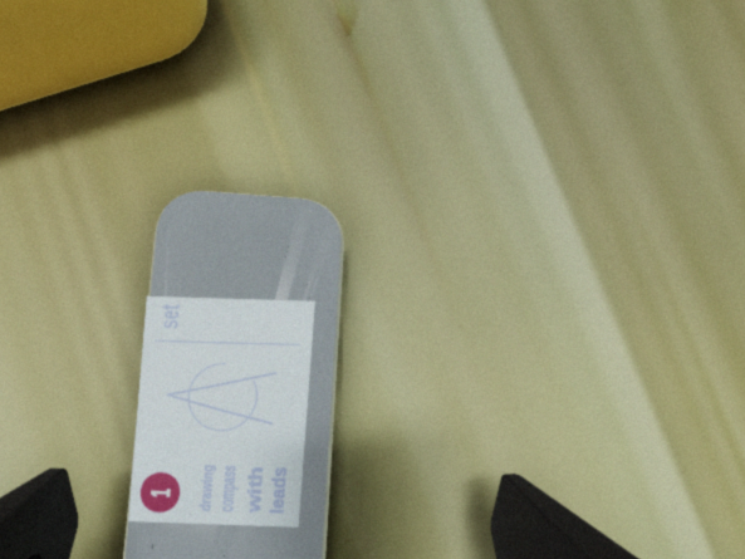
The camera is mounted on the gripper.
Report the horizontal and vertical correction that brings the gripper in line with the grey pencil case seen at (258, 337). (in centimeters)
Left: 0.7 cm; up: 1.8 cm
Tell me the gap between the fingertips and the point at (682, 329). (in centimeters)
About 11.3 cm
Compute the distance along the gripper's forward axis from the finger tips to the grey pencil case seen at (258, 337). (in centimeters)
About 3.0 cm
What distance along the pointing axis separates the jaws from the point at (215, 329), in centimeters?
About 3.1 cm
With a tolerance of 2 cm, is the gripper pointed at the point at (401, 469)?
No
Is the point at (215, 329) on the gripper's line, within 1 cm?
No
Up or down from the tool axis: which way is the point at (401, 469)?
Down
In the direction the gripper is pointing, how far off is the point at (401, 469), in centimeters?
About 2.7 cm
